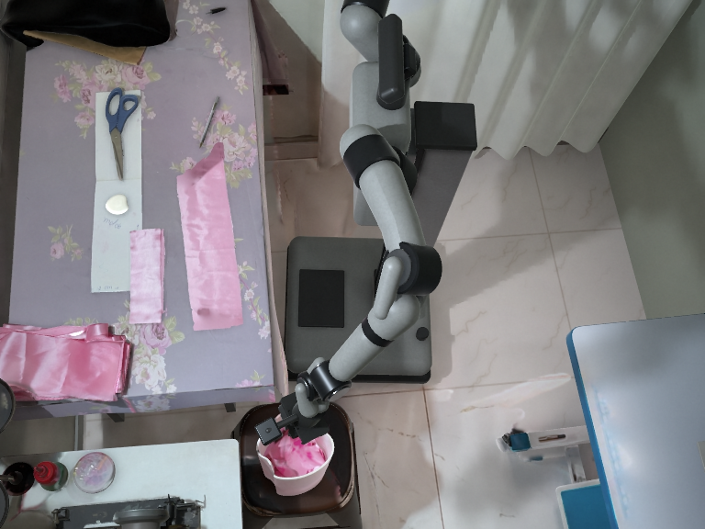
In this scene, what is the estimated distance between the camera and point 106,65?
192.9 cm

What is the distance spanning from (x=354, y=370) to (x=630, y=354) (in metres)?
0.858

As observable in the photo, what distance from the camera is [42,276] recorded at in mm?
1697

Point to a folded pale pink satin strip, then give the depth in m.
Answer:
(141, 264), 1.722 m

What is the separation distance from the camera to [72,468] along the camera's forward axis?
1.687m

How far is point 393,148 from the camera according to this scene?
1.473m

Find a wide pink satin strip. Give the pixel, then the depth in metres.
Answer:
[201, 225], 1.772 metres

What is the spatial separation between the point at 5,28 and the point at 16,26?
0.024 meters

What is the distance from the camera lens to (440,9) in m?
2.238

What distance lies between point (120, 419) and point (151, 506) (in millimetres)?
873

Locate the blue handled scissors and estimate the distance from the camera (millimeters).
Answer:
(121, 118), 1855 millimeters

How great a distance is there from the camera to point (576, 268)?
2863 mm

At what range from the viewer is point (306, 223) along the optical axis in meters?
2.860

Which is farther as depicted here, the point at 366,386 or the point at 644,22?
the point at 366,386

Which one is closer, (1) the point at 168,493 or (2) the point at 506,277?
(1) the point at 168,493

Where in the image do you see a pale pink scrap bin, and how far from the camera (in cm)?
(311, 481), 190.0 cm

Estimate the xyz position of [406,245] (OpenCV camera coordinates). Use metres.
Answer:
(0.088, -0.031, 1.275)

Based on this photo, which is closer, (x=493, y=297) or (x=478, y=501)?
(x=478, y=501)

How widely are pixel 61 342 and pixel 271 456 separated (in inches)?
23.95

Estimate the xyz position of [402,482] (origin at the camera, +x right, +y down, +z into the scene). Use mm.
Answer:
(162, 706, 2509)

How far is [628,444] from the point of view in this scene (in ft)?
5.953
